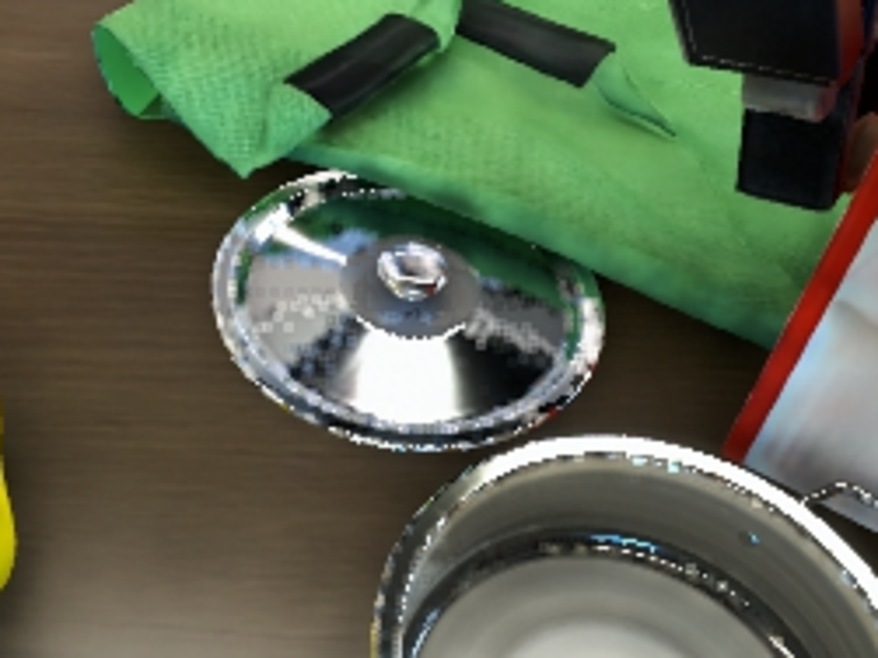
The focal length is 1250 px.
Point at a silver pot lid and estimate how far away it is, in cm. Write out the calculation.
Position in the image: (407, 358)
Opposite edges: (217, 255), (576, 392)
Size in pixels = sqrt((576 - 217)^2 + (392 - 255)^2) = 384 px
True size ≈ 9.5 cm
Distance from the camera = focal length * true size / size in pixels = 1250 * 9.5 / 384 = 30.9 cm
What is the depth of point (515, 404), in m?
0.29
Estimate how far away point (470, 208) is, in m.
0.33
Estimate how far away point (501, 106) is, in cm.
35.7
